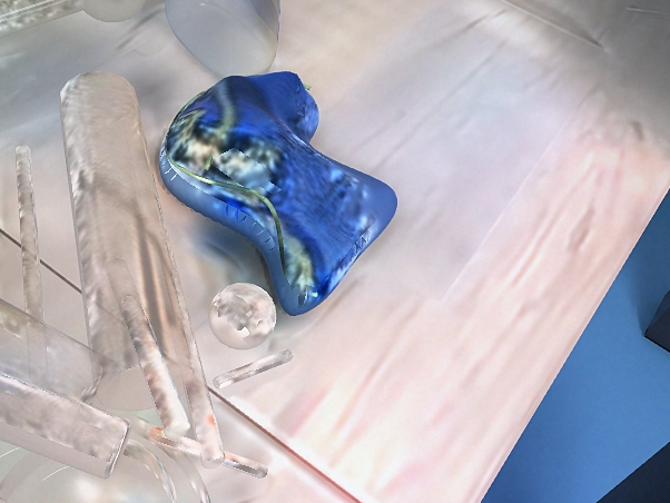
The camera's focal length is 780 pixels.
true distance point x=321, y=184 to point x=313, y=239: 33mm.
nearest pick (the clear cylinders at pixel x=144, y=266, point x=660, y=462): The clear cylinders at pixel x=144, y=266.
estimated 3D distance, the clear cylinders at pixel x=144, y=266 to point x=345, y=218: 114mm.
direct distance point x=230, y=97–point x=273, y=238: 86mm.
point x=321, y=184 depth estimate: 410mm.
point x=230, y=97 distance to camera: 428mm.
